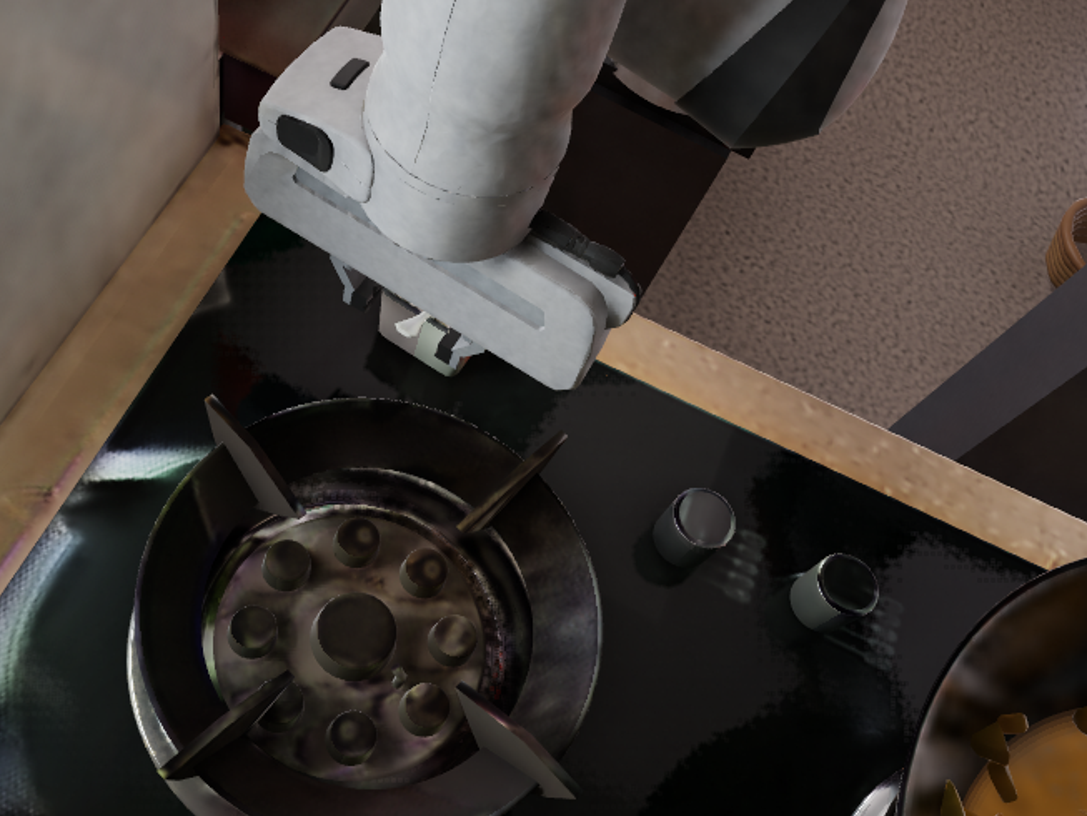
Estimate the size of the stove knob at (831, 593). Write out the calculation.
Physical size: about 5.0 cm
Opposite edges: (795, 614), (871, 571)
Size in pixels = sqrt((871 - 795)^2 + (614 - 571)^2) = 87 px
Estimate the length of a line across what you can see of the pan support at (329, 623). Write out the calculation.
Physical size: about 23.9 cm
Opposite edges: (133, 620), (602, 629)
Size in pixels = sqrt((602 - 133)^2 + (629 - 620)^2) = 469 px
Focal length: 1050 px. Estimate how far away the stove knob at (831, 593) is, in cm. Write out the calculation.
Depth = focal length * physical size / size in pixels = 1050 * 5.0 / 87 = 60.3 cm
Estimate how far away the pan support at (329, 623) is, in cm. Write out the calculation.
Depth = focal length * physical size / size in pixels = 1050 * 23.9 / 469 = 53.5 cm
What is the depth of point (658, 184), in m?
0.854
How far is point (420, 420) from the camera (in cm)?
59.1
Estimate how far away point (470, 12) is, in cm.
35.4
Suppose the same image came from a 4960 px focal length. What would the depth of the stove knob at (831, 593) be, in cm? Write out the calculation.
Depth = focal length * physical size / size in pixels = 4960 * 5.0 / 87 = 285.1 cm
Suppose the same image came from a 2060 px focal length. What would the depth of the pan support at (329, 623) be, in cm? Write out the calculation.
Depth = focal length * physical size / size in pixels = 2060 * 23.9 / 469 = 105.0 cm
